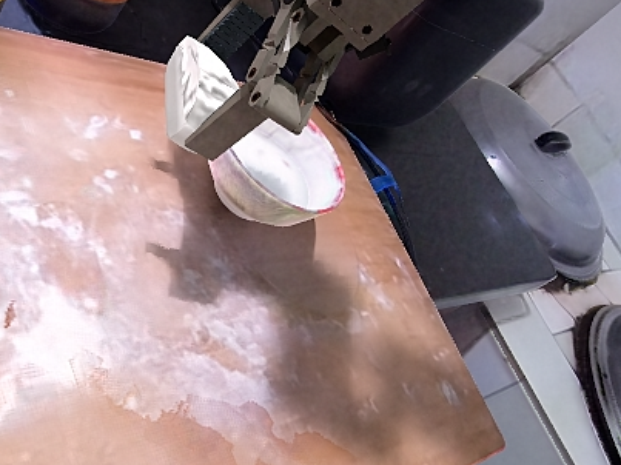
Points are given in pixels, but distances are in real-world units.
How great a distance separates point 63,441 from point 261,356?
0.150m

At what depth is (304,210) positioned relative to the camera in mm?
455

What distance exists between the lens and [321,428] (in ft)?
1.417

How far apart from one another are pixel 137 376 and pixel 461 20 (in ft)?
1.558

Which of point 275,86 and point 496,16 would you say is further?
point 496,16

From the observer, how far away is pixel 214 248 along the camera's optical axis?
462 millimetres

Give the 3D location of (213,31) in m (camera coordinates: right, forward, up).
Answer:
(-0.060, 0.389, 0.122)

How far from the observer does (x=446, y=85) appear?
0.749 meters

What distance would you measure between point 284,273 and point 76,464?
224 mm

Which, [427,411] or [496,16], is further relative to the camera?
[496,16]

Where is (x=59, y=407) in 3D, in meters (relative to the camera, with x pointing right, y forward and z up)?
(-0.128, 0.322, -0.089)

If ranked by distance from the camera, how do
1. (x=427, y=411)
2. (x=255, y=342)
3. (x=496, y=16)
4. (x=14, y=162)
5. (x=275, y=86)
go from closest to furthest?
(x=275, y=86) < (x=14, y=162) < (x=255, y=342) < (x=427, y=411) < (x=496, y=16)

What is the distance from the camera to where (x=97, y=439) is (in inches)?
12.82

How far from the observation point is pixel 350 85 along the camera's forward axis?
2.201 feet

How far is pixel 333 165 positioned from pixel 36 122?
22.6 cm

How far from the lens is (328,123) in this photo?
0.684 metres

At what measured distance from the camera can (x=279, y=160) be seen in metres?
0.522

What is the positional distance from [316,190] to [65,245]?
0.699ft

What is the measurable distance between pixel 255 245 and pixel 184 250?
0.069 meters

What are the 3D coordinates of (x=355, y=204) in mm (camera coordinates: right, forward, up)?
(42, 627, 28)

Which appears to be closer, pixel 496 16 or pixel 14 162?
pixel 14 162

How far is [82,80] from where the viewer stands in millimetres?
470

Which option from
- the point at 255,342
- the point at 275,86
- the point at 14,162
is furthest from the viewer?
the point at 255,342
